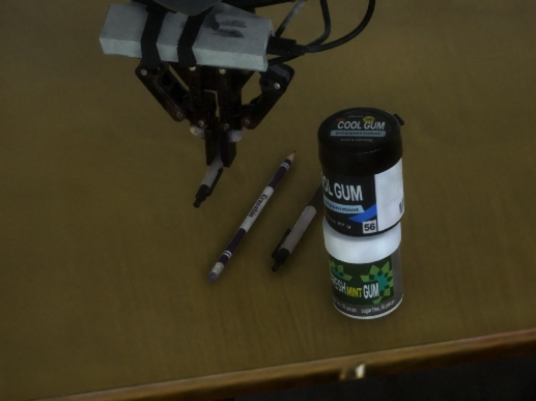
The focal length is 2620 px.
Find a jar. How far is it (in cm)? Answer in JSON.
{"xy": [372, 197], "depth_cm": 199.6}
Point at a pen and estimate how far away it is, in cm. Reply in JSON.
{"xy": [214, 170], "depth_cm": 216.8}
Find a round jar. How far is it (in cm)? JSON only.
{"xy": [360, 288], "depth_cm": 204.8}
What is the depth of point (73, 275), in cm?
214.4
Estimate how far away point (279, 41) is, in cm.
200.7
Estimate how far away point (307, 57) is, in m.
2.39
